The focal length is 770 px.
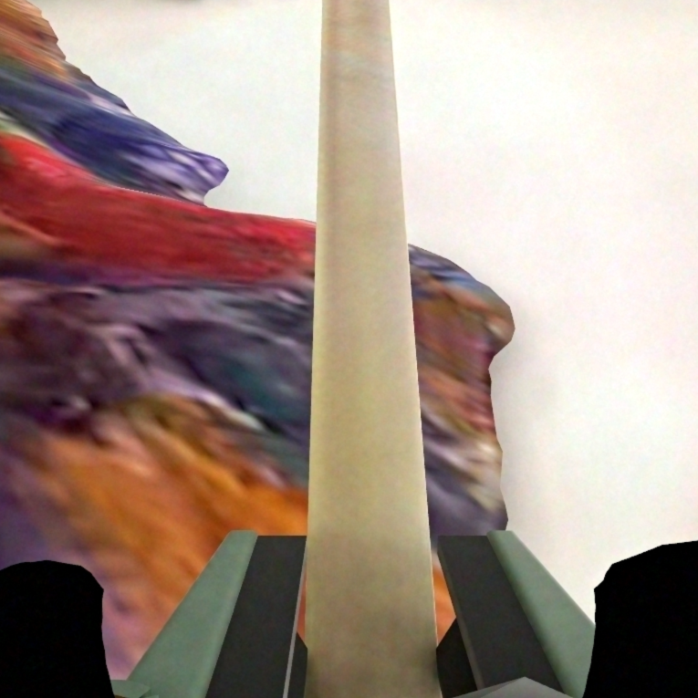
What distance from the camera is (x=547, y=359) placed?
13.04 inches

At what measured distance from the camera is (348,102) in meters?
0.208

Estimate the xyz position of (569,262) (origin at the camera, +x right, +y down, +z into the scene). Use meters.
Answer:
(0.107, -0.042, 0.375)

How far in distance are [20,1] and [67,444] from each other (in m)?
0.399

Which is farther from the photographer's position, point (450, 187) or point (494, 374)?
point (450, 187)

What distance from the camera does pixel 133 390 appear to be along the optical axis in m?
0.208

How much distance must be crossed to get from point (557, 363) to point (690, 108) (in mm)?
242

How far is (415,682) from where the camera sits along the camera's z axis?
117mm

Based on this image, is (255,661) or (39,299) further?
(39,299)

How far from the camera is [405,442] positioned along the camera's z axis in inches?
5.64

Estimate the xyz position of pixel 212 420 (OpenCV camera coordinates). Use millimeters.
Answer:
(-38, 20, 214)

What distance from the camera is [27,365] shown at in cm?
20.2

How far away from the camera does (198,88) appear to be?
48.5 cm

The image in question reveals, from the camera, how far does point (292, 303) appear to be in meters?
0.273

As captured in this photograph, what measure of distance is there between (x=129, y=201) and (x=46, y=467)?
0.123m

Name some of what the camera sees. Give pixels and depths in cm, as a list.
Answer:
- light wooden ruler [359, 597]: 12.5 cm

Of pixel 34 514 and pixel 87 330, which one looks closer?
pixel 34 514

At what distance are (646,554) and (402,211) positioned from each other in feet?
0.558
